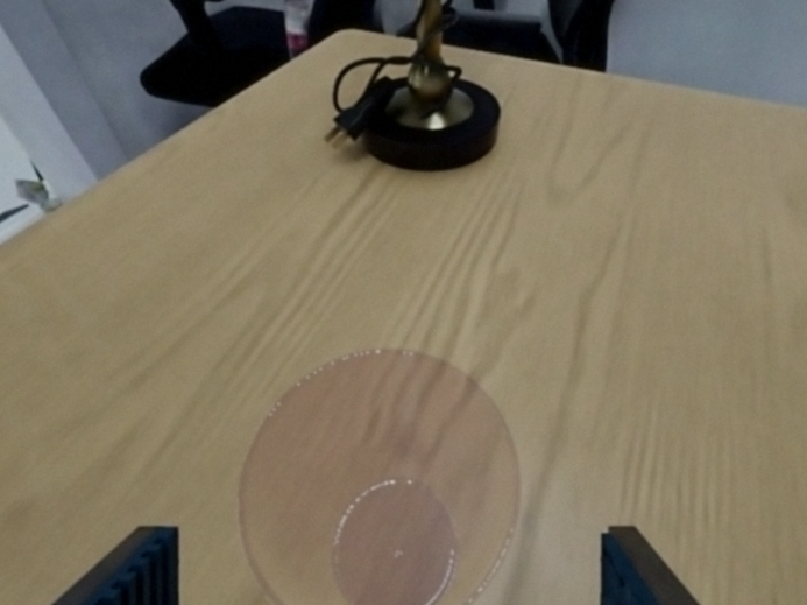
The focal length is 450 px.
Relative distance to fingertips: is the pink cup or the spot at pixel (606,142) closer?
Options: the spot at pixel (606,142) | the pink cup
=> the pink cup
